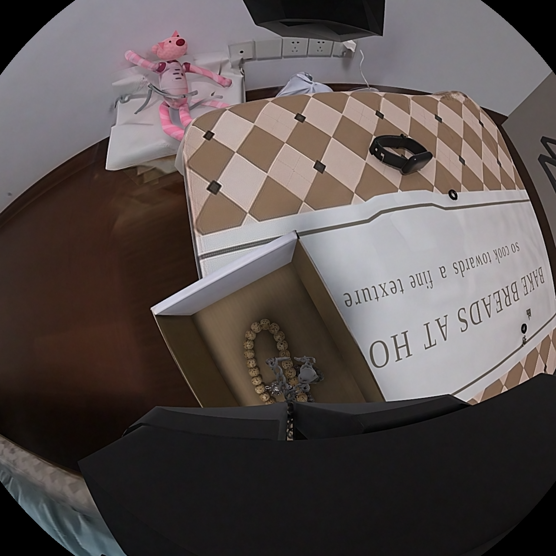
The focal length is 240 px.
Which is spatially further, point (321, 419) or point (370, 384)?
point (370, 384)

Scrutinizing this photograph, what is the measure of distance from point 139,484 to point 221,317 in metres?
0.216

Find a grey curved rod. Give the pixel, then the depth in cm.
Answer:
(183, 96), 47.3 cm

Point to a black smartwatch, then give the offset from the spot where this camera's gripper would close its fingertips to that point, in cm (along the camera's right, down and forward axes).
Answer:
(391, 157), offset (12.9, -20.1, 14.2)

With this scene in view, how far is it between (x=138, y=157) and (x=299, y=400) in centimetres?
69.2

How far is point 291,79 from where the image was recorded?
0.588m

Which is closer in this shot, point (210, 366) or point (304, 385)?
point (304, 385)

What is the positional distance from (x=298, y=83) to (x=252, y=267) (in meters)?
0.733

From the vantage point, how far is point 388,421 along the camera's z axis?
22mm

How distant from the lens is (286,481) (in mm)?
15

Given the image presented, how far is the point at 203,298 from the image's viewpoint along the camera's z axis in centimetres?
18.4

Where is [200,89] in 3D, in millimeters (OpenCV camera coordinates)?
(-244, -598, 557)

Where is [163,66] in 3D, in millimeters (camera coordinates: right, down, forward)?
(-323, -594, 420)

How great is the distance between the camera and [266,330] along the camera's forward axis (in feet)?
0.726

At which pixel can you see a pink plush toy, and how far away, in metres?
(170, 47), 0.370 metres

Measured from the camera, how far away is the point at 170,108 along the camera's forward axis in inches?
21.43

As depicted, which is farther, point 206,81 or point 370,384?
point 206,81

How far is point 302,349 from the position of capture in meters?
0.219

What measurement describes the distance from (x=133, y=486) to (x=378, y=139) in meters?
0.319

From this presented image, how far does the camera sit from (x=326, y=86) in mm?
592

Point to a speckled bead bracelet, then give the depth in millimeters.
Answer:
(282, 345), 208 millimeters
